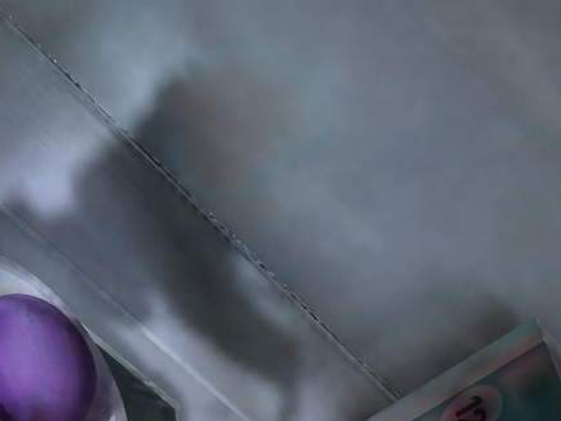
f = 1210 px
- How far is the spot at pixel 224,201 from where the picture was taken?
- 865 mm
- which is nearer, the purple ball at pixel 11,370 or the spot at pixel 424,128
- the purple ball at pixel 11,370
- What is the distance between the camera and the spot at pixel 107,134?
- 812 mm
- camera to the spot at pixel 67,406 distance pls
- 647 mm
